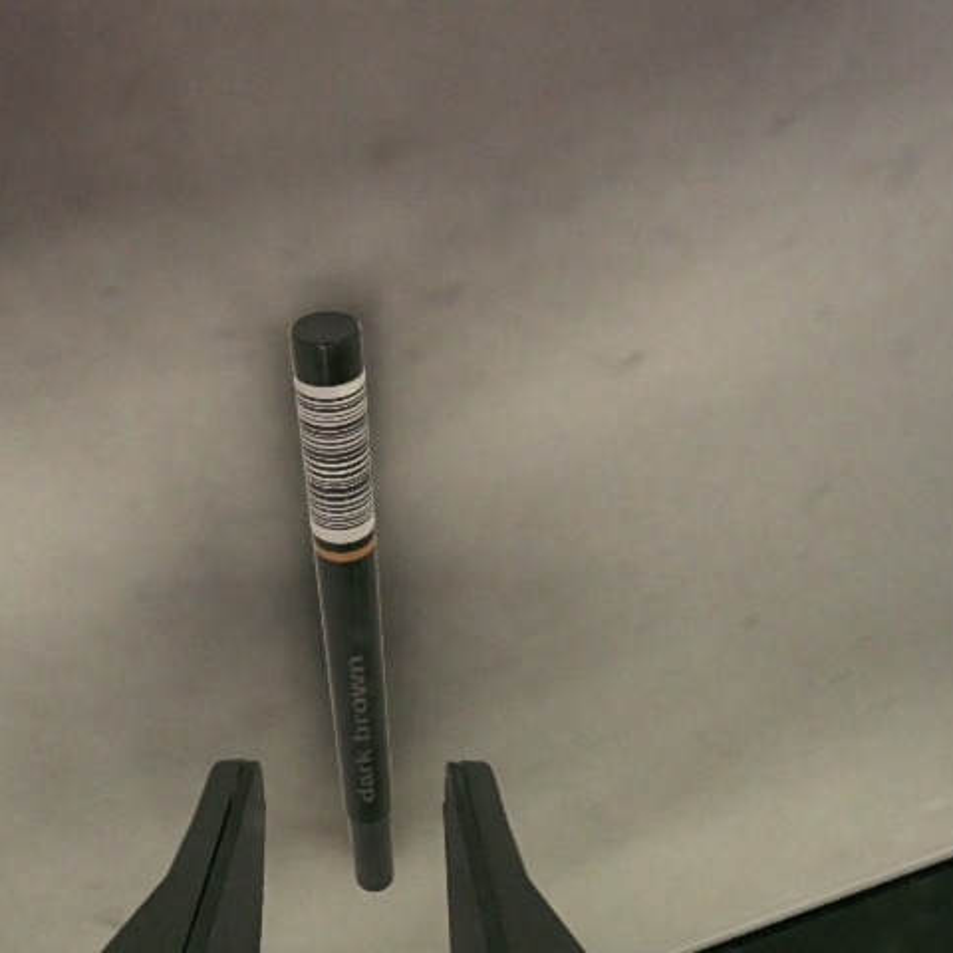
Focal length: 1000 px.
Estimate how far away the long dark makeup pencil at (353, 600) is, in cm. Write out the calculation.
Actual size ~ 1.0 cm
Endpoints: (319, 603), (379, 599)
Size in the image = sqrt((379 - 319)**2 + (603 - 599)**2) = 60 px
Depth = focal length * actual size / size in the image = 1000 * 1.0 / 60 = 16.7 cm
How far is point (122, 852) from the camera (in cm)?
23.1
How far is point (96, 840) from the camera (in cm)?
22.8
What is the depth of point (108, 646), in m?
0.19
